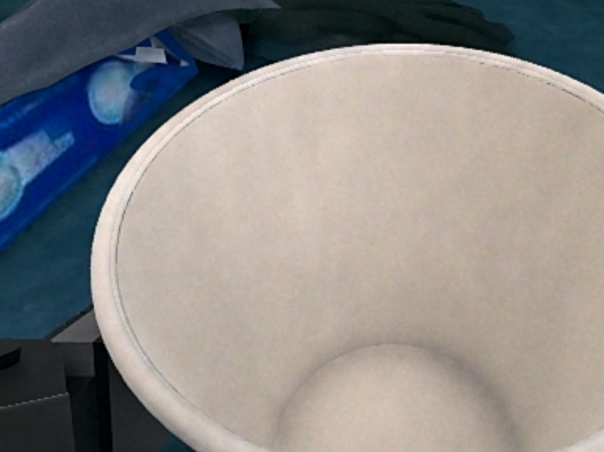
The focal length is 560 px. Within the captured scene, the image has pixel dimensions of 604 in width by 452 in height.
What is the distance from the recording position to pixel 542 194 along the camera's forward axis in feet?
0.30

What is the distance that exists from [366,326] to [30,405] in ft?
0.34

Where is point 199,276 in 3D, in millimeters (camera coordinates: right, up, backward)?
(-16, -8, -92)

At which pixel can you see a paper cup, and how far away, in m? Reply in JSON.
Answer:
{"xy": [462, 363], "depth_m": 0.135}

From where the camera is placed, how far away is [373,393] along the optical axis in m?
0.13

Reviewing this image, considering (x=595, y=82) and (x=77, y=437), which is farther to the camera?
(x=595, y=82)

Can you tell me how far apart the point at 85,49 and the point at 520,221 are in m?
0.23

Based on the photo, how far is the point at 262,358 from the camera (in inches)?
4.66

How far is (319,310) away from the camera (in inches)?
5.05

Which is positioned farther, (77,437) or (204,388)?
(204,388)

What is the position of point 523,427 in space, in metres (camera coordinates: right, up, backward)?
(0.047, -0.042, -0.117)

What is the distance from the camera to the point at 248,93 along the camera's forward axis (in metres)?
0.09

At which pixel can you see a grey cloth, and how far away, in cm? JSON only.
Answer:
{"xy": [64, 33], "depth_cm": 25.8}

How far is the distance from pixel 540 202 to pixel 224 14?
284mm

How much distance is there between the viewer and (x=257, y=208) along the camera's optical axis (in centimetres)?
10.2

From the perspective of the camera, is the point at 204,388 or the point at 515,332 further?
the point at 515,332

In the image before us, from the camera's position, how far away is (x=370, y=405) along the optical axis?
132 millimetres

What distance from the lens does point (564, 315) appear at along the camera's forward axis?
0.10 meters

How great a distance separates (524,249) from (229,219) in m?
0.05
